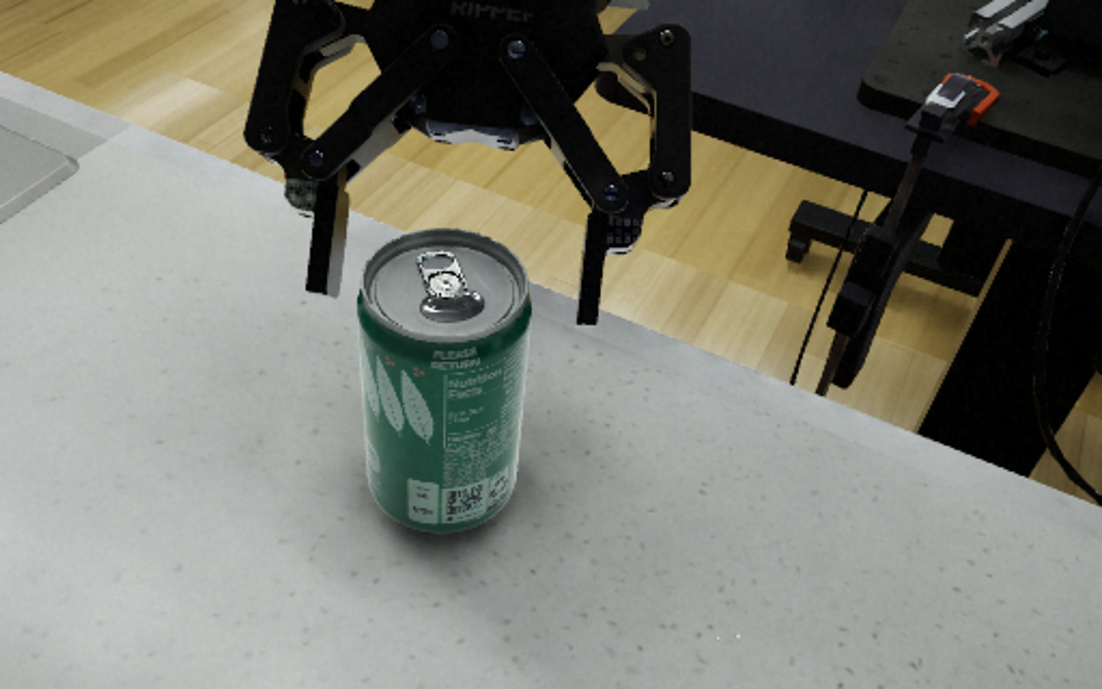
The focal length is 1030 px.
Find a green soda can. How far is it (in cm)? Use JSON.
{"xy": [425, 336], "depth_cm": 31.3}
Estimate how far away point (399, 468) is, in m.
0.358
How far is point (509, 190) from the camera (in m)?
2.015
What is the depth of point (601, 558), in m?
0.384
